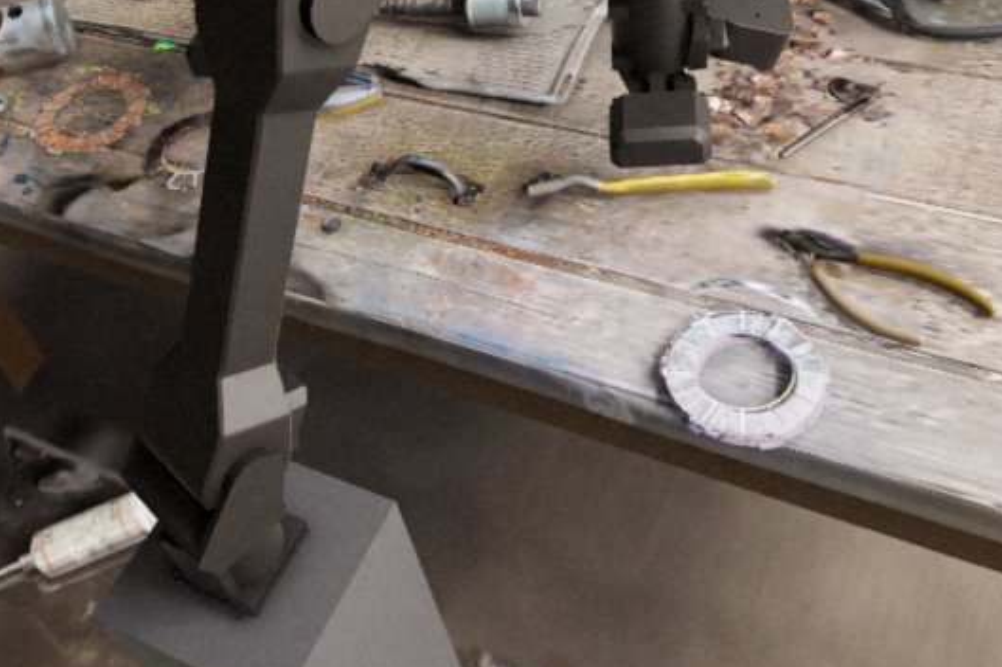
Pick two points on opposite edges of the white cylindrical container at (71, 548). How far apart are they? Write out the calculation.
Actual span ≈ 5.8 cm
Opposite edges: (60, 521), (79, 566)
Apparent span = sqrt((79 - 60)^2 + (566 - 521)^2) = 49 px
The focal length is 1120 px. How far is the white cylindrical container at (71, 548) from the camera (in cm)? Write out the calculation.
Depth = focal length * actual span / apparent span = 1120 * 5.8 / 49 = 132.6 cm
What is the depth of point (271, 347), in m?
0.591
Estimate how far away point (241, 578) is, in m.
0.659
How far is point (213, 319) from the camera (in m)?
0.570
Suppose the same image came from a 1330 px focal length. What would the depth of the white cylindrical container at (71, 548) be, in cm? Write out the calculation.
Depth = focal length * actual span / apparent span = 1330 * 5.8 / 49 = 157.4 cm
